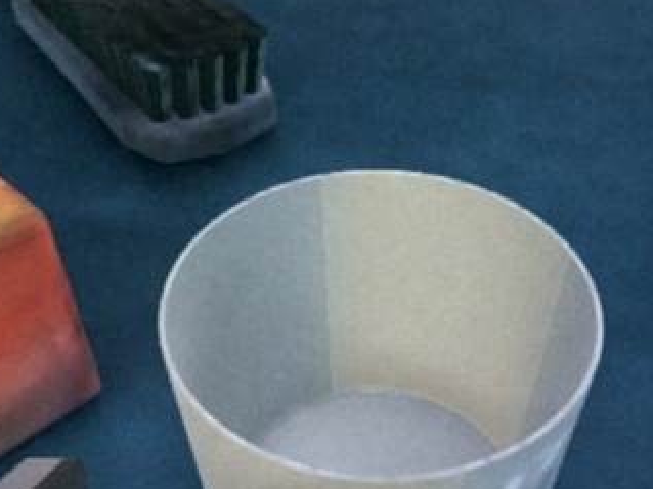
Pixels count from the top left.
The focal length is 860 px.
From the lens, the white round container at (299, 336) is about 14 cm away.
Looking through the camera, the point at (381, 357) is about 15 cm away.
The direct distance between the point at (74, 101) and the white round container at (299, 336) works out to 12 cm.
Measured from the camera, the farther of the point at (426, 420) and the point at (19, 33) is the point at (19, 33).
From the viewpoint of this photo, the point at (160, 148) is 20 cm away.
